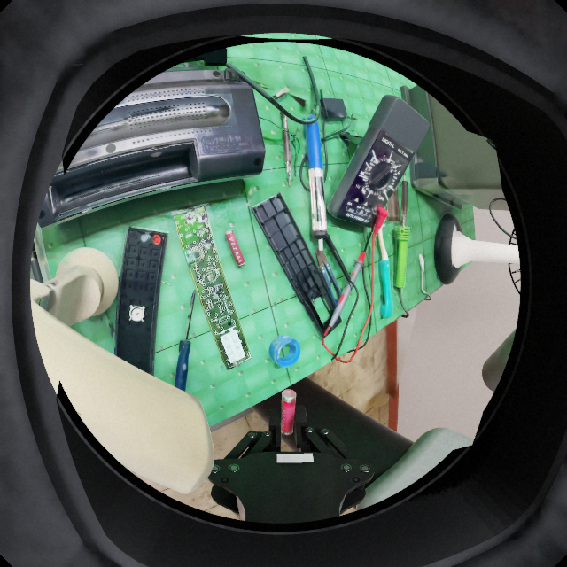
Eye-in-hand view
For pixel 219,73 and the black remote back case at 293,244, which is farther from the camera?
The black remote back case at 293,244.

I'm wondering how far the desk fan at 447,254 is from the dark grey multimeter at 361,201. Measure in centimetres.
34.3cm.

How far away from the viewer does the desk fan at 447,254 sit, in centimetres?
54.4cm.

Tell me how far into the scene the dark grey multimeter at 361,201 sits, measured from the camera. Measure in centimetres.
34.4cm.

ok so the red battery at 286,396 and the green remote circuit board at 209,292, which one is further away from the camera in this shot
The green remote circuit board.

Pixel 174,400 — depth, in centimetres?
6.8cm.

